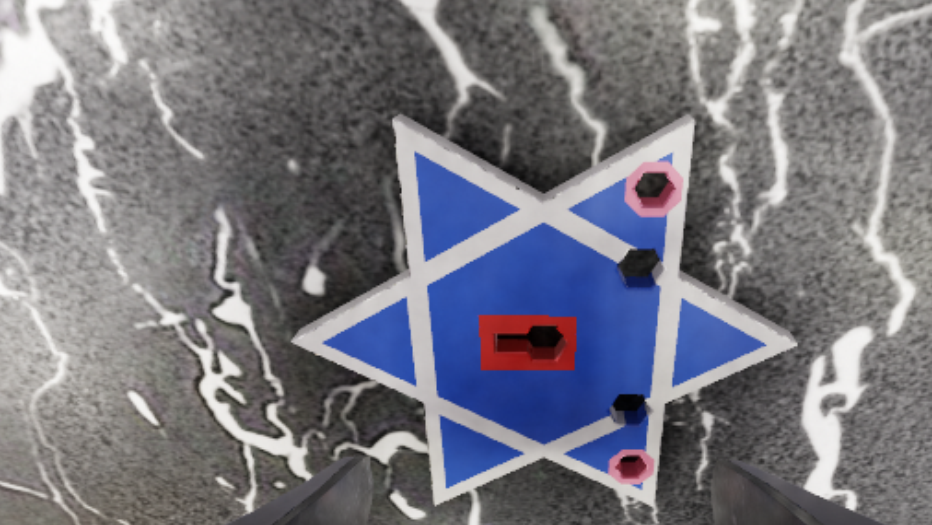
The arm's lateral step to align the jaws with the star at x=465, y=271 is 14 millimetres to the left.
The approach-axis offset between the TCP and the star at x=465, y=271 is 16 millimetres.
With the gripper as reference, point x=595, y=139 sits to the right.
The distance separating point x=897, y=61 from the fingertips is 108 millimetres.
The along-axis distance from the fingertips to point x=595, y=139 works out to 28 millimetres.
